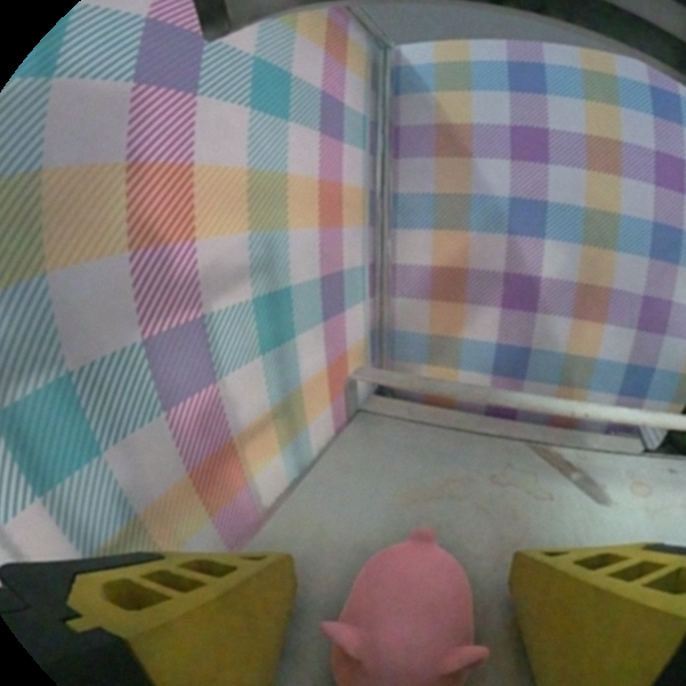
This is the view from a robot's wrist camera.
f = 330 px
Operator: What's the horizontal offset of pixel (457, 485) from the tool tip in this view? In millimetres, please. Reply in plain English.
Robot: Roughly 22 millimetres to the right for pixel (457, 485).
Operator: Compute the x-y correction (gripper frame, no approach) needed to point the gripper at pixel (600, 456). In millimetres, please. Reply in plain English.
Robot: You'd move 96 millimetres to the right and 11 millimetres up.
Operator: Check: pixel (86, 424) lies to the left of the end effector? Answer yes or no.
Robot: yes
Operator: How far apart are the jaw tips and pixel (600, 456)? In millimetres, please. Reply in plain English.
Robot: Around 111 millimetres to pixel (600, 456).
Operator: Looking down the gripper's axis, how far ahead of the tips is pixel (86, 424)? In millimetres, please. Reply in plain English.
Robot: 126 millimetres forward.
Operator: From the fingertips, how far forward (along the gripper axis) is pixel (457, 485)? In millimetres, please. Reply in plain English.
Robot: Roughly 45 millimetres.
